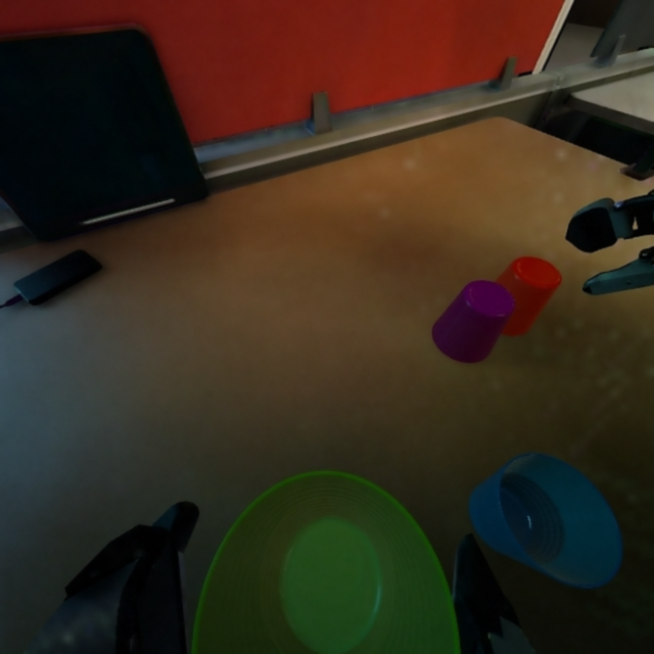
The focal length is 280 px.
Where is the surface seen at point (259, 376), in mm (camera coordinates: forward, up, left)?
(347, -61, 84)

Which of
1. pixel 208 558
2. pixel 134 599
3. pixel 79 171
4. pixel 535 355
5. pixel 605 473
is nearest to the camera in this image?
pixel 134 599

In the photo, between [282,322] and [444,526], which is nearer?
[444,526]

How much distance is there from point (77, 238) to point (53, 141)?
0.15m

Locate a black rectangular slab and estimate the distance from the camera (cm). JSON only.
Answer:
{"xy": [43, 289], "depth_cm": 41.8}

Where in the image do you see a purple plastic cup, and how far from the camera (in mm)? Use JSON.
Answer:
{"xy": [459, 335], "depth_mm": 332}

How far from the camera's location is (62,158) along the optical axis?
452 mm

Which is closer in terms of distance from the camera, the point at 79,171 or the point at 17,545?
the point at 17,545

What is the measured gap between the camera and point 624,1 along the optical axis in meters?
0.86

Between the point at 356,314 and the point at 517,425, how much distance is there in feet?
0.76

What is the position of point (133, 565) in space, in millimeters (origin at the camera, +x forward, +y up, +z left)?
(67, -58, 47)

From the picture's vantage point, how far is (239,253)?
482mm

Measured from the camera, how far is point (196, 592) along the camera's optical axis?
0.23m

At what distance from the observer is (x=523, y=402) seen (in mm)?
326

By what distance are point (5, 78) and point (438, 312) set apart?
68.7 cm

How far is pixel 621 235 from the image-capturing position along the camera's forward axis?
30.9 centimetres

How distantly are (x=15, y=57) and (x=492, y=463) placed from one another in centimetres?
78.8

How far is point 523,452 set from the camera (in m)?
0.29

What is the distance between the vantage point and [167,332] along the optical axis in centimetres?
38.6

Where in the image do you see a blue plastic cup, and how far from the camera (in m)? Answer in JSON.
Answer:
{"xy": [584, 528], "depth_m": 0.209}
